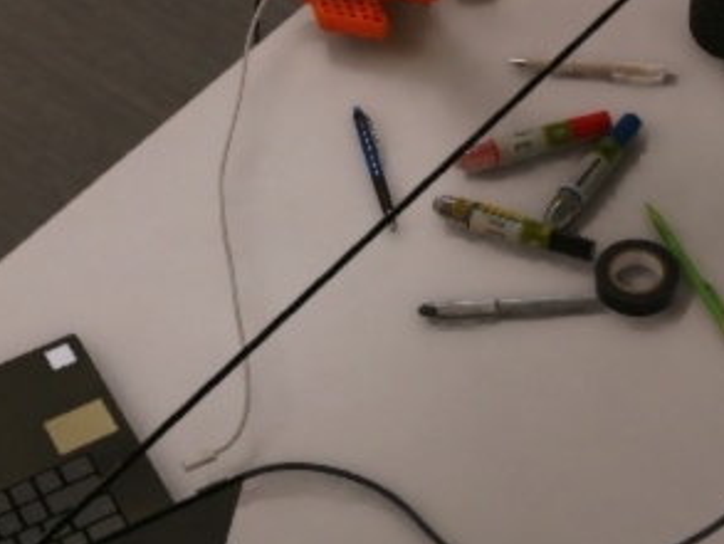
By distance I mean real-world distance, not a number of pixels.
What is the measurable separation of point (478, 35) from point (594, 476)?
0.453 meters

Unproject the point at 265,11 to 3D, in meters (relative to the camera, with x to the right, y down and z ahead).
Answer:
(-0.122, -0.329, 3.148)

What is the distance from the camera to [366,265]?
6.322 ft

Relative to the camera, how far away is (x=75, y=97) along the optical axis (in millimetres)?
3065

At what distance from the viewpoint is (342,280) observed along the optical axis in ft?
6.295

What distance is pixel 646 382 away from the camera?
6.052 feet

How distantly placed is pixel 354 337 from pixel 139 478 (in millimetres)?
203

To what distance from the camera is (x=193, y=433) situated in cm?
183.3

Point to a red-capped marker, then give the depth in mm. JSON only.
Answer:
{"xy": [480, 152], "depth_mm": 1969}

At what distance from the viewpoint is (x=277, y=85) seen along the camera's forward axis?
2054mm

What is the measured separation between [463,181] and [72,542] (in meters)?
0.442

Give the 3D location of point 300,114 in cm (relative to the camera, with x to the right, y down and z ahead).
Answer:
(-5.0, -12.8, 203.1)

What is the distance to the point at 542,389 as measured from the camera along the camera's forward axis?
1845 millimetres

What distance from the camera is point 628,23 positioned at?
6.832ft

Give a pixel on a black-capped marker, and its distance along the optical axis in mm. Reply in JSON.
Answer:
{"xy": [517, 223], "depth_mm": 1920}

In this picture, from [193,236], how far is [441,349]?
224 millimetres
